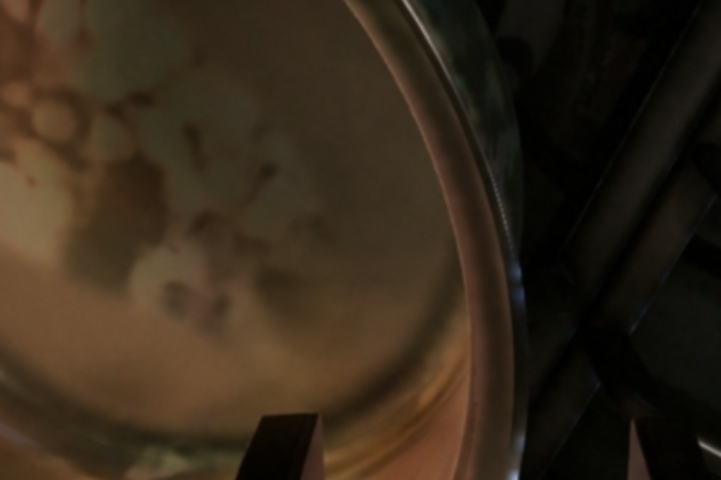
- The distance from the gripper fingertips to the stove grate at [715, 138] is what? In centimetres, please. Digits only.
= 14.5
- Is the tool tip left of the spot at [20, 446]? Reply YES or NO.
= NO
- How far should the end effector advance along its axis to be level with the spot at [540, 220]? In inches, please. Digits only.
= 7.1
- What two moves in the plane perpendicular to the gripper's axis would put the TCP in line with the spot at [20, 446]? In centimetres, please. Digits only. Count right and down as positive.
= -10.9, 6.5
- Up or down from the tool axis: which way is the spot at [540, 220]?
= down
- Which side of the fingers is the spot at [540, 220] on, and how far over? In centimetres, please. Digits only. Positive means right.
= 2.0
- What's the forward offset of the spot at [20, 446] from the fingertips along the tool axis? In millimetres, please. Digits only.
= 116
